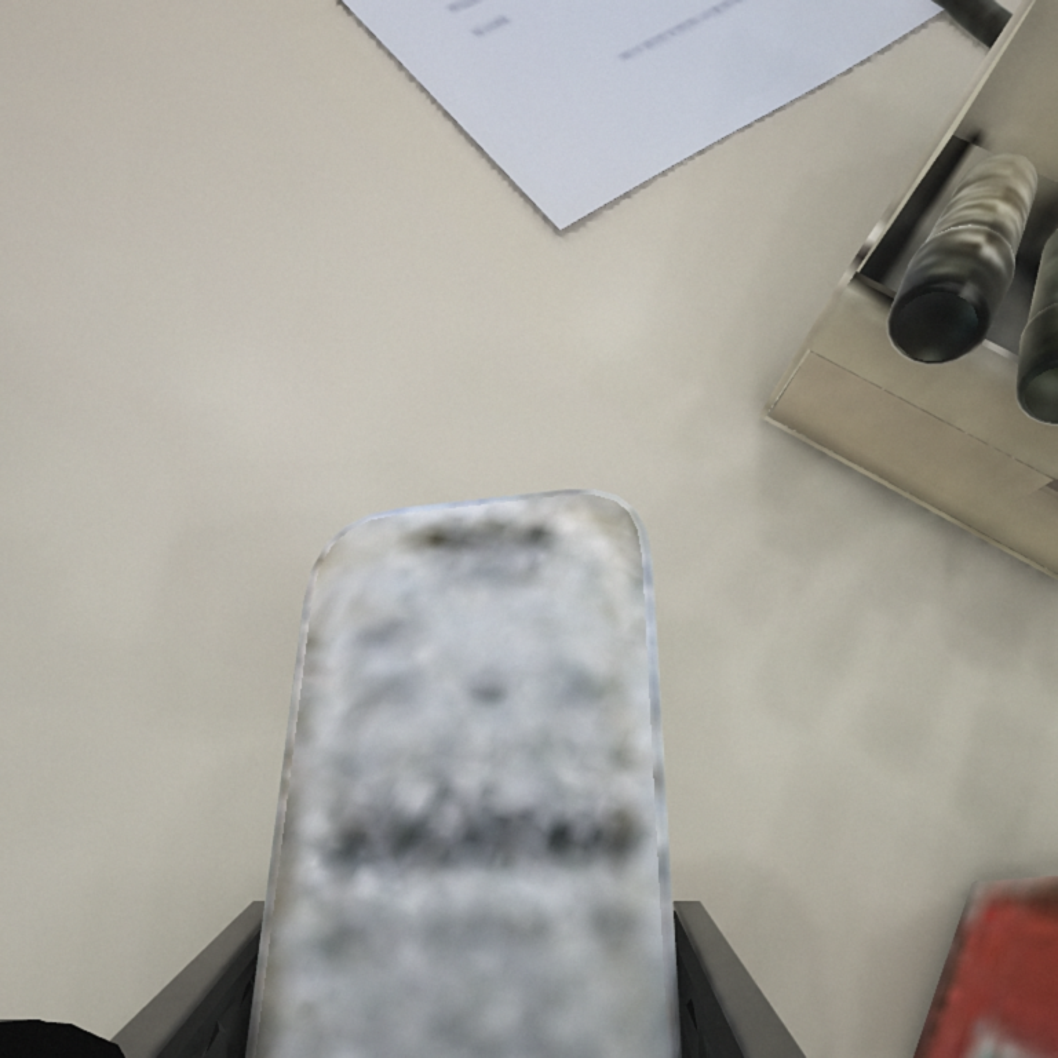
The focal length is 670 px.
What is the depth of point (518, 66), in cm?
28.5
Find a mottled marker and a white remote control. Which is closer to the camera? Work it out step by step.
Mottled marker: pixel (985, 216), depth ≈ 15.7 cm
White remote control: pixel (533, 740), depth ≈ 8.8 cm
Comparison: 8.8 < 15.7
Answer: white remote control
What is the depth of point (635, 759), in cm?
8.8
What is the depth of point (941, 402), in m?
0.18
